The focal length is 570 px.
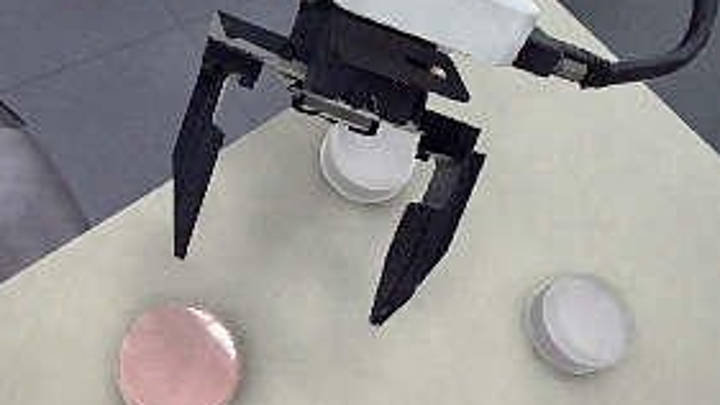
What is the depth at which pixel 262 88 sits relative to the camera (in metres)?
1.33

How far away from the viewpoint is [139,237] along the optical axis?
10.68 inches

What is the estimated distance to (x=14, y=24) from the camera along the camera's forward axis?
1.18 metres

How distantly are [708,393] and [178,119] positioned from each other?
1.08m

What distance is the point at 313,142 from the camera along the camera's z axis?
33.4 centimetres

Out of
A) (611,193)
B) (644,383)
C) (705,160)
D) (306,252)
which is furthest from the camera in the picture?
(705,160)

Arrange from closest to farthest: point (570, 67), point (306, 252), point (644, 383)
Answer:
1. point (570, 67)
2. point (306, 252)
3. point (644, 383)

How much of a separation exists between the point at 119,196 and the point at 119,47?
0.37 meters

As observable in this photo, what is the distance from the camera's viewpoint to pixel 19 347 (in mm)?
228

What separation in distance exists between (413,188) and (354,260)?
0.06 m

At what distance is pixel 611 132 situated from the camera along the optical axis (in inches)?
16.59

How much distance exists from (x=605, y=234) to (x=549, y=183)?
4.5cm

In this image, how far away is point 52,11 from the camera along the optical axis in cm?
122.5

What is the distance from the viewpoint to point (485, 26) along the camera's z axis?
5.61 inches

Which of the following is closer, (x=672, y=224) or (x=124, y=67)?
(x=672, y=224)

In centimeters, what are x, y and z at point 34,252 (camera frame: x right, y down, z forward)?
(-24.8, 3.7, 39.8)

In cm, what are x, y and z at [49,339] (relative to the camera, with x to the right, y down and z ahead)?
(-14.0, 6.1, 23.4)

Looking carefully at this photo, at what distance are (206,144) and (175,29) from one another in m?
1.24

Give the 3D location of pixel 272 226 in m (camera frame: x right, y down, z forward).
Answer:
(-0.048, 0.013, 0.300)

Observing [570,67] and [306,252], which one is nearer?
[570,67]

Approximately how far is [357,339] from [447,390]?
52 mm

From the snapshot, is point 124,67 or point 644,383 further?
point 124,67

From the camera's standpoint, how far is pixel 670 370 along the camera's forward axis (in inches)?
13.65
